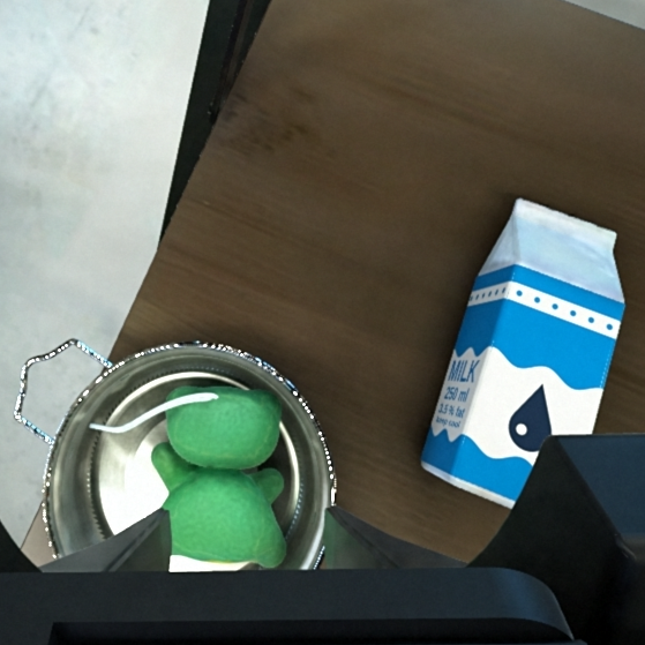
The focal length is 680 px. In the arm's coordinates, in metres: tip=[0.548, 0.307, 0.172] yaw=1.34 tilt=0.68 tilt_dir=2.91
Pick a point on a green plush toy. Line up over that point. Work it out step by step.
Green plush toy: at (203, 437)
Spot straight below the gripper: (245, 466)
Error right in the picture ≈ -0.014 m
Error up in the picture ≈ 0.011 m
Picture right, in the arm's axes = (cos(yaw), sin(yaw)) = (cos(1.34), sin(1.34)) = (0.229, 0.973)
Picture up, in the arm's axes = (-sin(yaw), cos(yaw)) = (-0.973, 0.229)
Move = error right * picture right + error up * picture up = -0.014 * (0.229, 0.973) + 0.011 * (-0.973, 0.229) = (-0.014, -0.011) m
Goal = tip + move = (0.548, 0.307) + (-0.014, -0.011) = (0.534, 0.296) m
Distance to move = sqrt((-0.014)^2 + (-0.011)^2) = 0.018 m
Already lined up (within 0.02 m)? 0.018 < 0.02, so yes
